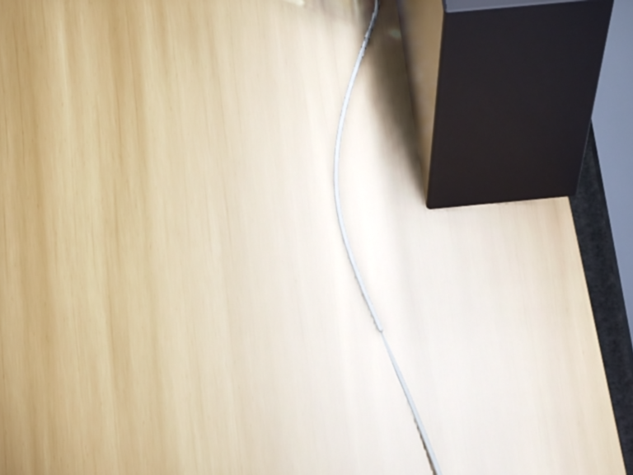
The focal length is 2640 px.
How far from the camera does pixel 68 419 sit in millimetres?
2269

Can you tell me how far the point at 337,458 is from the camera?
2.25 m

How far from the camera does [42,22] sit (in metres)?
2.45

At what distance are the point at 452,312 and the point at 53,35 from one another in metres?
0.46

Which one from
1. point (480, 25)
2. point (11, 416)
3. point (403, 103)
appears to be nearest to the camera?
point (480, 25)

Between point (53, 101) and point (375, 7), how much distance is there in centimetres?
31.1

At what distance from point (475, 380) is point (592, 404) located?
0.10 m

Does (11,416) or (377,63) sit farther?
(377,63)

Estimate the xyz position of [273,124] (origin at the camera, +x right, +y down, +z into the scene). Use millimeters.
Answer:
(-39, -102, 2404)

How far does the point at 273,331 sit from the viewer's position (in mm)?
2309

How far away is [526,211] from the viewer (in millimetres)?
2365

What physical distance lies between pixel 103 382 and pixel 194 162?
0.23 meters

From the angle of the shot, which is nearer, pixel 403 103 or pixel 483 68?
pixel 483 68

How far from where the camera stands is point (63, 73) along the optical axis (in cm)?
242.8

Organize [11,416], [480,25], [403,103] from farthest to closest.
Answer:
[403,103]
[11,416]
[480,25]

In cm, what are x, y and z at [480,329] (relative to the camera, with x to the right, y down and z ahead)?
(14.3, 8.0, 231.0)

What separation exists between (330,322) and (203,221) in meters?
0.15

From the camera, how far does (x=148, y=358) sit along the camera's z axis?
229.6 cm

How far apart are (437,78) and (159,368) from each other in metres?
0.36

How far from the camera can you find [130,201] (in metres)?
2.37

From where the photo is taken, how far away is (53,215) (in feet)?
7.74

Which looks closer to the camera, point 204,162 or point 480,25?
point 480,25

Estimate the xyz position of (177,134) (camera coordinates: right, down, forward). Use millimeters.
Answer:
(-126, -94, 2400)
